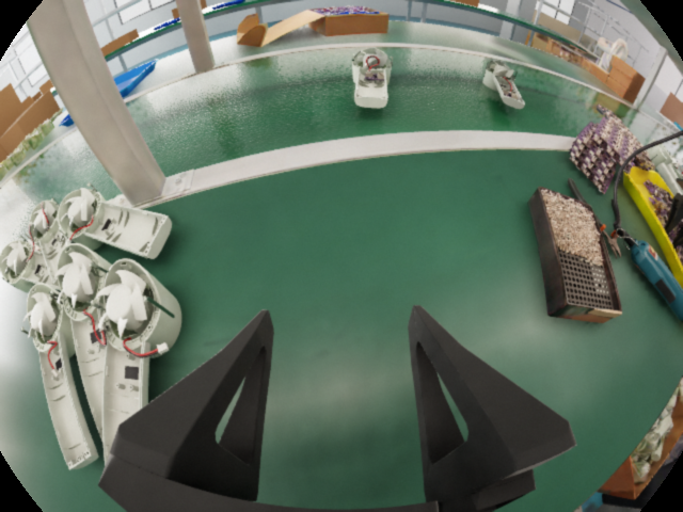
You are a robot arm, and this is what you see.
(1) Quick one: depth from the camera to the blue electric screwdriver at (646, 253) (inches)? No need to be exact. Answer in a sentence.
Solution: The distance from the camera to the blue electric screwdriver at (646, 253) is 7 inches.
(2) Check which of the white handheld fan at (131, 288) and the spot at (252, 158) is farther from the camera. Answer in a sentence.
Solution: From the camera's viewpoint, the farther of the white handheld fan at (131, 288) and the spot at (252, 158) is the spot at (252, 158).
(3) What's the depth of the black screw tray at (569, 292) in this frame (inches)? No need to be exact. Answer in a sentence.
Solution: The camera depth at the black screw tray at (569, 292) is 7 inches.
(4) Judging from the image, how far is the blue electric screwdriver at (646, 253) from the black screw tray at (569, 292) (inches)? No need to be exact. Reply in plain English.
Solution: Straight-line distance, the blue electric screwdriver at (646, 253) to the black screw tray at (569, 292): 7 inches.
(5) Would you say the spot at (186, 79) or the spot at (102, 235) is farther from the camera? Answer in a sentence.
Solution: Of the spot at (186, 79) and the spot at (102, 235), the one with the larger depth is the spot at (186, 79).
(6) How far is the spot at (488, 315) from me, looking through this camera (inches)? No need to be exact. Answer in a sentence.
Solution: The camera is separated from the spot at (488, 315) by 7 inches.
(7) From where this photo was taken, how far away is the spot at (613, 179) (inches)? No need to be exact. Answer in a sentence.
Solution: The z-distance from the camera to the spot at (613, 179) is 11 inches.
